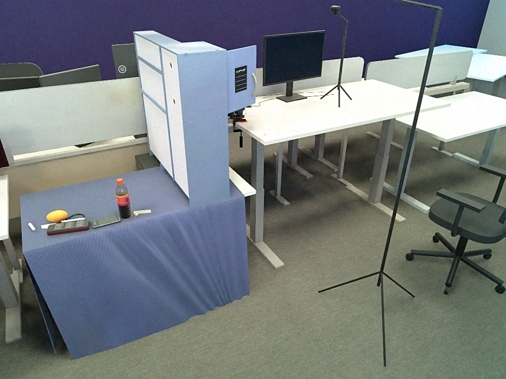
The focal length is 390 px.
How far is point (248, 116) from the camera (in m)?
2.519
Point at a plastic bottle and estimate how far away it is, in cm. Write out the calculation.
Position in the image: (124, 196)
Opposite edges: (119, 178), (127, 219)
Span in pixels = √((127 - 119)² + (219 - 178)²) = 42 px
Real span ≈ 22.4 cm
Distance = focal length × real span / span in pixels = 390 × 22.4 / 42 = 208.0 cm
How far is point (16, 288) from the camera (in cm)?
254.3
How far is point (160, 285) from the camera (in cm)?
220.6
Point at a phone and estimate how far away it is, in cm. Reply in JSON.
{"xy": [96, 225], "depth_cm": 195.5}
